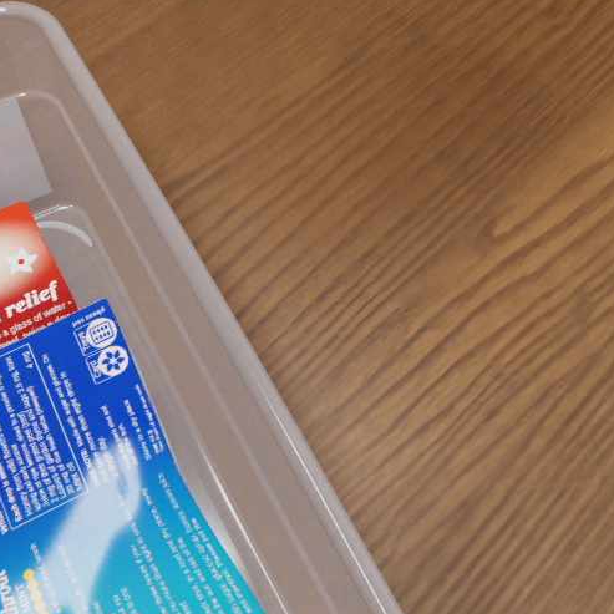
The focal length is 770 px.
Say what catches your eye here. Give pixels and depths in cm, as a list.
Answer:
- blue box (10,522): 20.6 cm

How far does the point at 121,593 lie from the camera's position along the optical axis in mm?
199

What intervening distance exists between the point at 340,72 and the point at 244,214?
0.099 meters

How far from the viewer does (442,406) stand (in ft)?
1.009

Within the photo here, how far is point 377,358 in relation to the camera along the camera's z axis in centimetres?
31.6

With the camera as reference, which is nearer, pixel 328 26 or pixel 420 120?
pixel 420 120

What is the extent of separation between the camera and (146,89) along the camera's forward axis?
379 mm

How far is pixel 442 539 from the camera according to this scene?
0.924 ft

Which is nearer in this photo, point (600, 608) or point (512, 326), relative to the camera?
point (600, 608)

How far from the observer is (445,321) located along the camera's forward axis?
12.84 inches

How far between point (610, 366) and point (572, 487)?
0.057m

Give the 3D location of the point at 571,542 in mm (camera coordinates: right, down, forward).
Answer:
(98, 87, 285)

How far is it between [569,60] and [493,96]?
0.049m

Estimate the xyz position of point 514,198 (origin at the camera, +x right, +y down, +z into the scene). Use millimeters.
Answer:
(95, -49, 360)

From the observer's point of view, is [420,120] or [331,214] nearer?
[331,214]

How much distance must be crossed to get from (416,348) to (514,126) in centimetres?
13.3

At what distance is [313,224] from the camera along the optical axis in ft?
1.135

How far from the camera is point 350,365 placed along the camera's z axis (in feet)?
1.029
